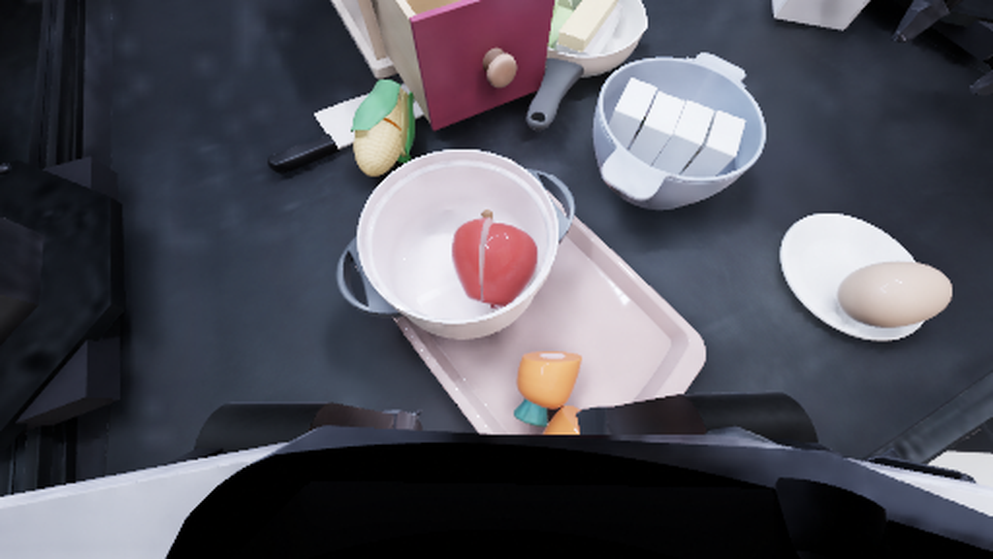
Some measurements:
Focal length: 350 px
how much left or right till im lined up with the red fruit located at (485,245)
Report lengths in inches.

0.3 left

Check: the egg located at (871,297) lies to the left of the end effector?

no

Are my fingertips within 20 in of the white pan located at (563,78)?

yes

